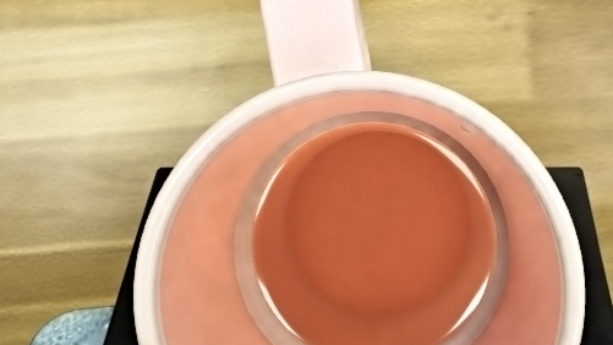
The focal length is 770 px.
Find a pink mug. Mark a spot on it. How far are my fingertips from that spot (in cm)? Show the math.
Where the fingertips would meet: pixel (373, 182), depth ≈ 14.2 cm
Pink mug: pixel (383, 291), depth ≈ 14.5 cm
Ahead = object depth - fingertip depth = 14.5 - 14.2 = 0.3 cm
Right of the fingertips ≈ 0.2 cm
Down from the fingertips ≈ 2.1 cm
Total distance = √(ahead² + right² + down²) = √(0.3² + 0.2² + 2.1²) = 2.1 cm
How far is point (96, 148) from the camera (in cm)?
18.9
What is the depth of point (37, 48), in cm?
18.9
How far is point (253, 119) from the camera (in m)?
0.11
